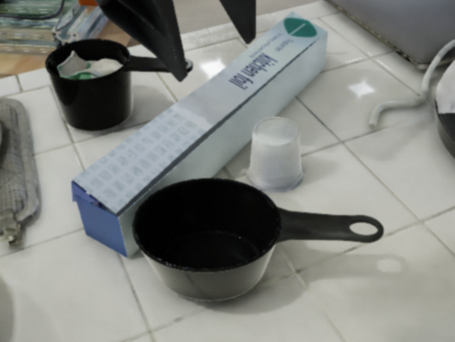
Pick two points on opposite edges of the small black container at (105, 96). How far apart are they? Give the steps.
Real span: about 8.6 cm
Opposite edges: (96, 38), (124, 120)
Span in the image = sqrt((124 - 96)^2 + (120 - 38)^2) = 87 px
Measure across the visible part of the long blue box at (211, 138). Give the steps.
Real span: about 7.1 cm
Opposite edges: (177, 102), (231, 158)
Span in the image = sqrt((231 - 177)^2 + (158 - 102)^2) = 78 px
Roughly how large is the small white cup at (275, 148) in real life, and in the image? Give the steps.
Real span: about 6.4 cm
Opposite edges: (275, 116), (275, 193)
Span in the image = 193 - 116 = 77 px
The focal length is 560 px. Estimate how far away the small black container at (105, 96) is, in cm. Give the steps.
Depth = focal length * real span / span in the image = 560 * 8.6 / 87 = 55.4 cm
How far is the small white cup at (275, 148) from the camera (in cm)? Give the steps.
Depth = focal length * real span / span in the image = 560 * 6.4 / 77 = 46.5 cm
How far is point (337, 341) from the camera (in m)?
0.368
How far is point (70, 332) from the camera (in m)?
0.378
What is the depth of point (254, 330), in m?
0.375
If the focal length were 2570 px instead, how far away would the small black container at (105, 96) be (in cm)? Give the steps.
Depth = focal length * real span / span in the image = 2570 * 8.6 / 87 = 254.0 cm
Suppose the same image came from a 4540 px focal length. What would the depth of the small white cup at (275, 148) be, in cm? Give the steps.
Depth = focal length * real span / span in the image = 4540 * 6.4 / 77 = 377.4 cm
